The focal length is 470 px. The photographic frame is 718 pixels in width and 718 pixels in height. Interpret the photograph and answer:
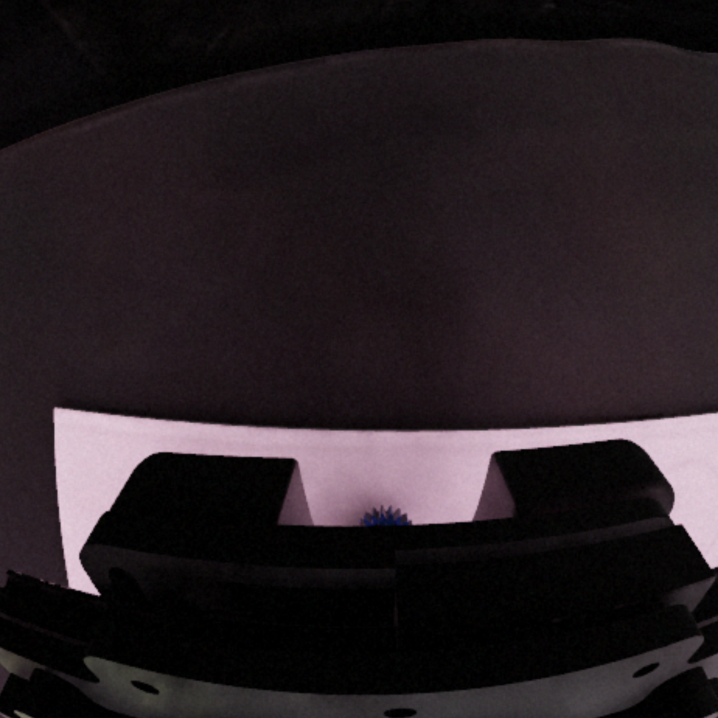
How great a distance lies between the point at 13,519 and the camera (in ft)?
0.634

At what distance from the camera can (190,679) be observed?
0.027 metres

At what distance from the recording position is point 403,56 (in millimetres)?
188

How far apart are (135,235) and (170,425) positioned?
88 mm

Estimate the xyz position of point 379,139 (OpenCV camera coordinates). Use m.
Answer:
(0.009, -0.097, 0.189)

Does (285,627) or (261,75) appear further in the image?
(261,75)

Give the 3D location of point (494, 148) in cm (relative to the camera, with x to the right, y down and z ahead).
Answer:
(6.2, -9.4, 18.8)

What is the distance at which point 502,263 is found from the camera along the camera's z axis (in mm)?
188

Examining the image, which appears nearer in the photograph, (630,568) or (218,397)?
(630,568)

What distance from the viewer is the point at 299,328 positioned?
0.190m

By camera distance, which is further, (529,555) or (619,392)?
(619,392)

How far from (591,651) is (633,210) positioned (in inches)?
8.51

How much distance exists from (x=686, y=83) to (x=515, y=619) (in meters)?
0.285

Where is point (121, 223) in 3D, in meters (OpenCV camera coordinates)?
(-0.113, -0.062, 0.194)

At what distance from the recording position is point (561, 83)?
0.608 ft

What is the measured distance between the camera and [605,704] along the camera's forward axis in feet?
0.099

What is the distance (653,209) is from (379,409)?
0.163 meters

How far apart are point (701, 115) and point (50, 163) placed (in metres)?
0.359

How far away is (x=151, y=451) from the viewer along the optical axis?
0.607 feet

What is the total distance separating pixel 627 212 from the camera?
0.186m

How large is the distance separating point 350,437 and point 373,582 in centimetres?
14.6
